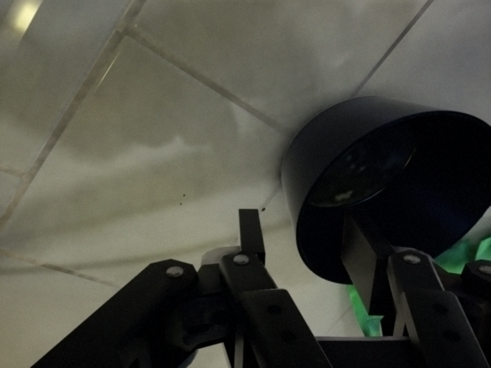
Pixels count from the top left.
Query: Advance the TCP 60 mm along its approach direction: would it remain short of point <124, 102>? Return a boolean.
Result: False
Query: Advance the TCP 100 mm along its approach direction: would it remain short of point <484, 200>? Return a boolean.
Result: False
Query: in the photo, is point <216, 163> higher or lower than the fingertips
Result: Higher
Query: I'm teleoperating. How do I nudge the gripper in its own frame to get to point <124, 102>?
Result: Left: 68 mm, up: 44 mm and forward: 29 mm
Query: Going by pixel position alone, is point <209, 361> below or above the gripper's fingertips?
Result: Below
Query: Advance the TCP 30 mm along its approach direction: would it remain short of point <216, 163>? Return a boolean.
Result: True
